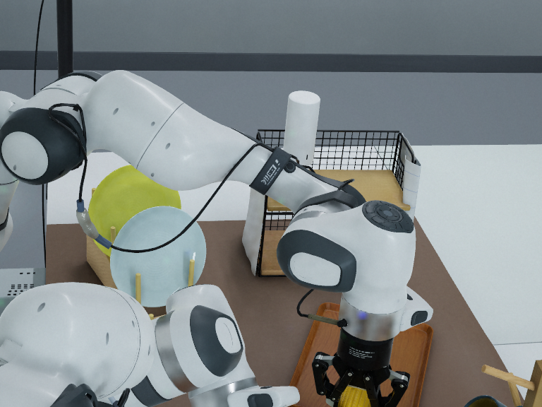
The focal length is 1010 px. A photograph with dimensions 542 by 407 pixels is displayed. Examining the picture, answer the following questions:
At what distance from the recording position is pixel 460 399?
1.711 m

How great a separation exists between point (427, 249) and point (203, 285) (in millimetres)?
943

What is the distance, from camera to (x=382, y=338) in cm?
135.3

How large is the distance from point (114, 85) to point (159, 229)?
0.524 metres

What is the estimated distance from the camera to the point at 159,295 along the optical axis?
182.2cm

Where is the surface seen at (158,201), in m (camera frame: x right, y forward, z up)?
(-0.211, 1.890, 0.003)

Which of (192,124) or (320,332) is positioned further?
(320,332)

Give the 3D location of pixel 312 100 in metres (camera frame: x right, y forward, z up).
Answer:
(0.077, 1.848, 0.189)

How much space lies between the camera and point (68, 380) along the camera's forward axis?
0.845 meters

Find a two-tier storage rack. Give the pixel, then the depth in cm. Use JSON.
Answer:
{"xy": [375, 188], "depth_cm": 200.0}

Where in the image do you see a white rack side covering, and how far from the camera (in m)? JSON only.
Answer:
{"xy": [250, 228], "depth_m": 2.035}

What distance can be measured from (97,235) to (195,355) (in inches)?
13.55

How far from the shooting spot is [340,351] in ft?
4.599

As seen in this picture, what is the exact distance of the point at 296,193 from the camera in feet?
4.663

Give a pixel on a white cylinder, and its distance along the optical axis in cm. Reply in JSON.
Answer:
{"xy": [295, 121], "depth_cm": 185.8}

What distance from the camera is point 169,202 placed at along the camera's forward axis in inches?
74.82

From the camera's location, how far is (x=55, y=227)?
6.784 ft

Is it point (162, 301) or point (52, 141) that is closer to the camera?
point (52, 141)

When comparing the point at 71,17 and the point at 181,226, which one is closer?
the point at 181,226

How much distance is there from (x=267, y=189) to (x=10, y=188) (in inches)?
14.77
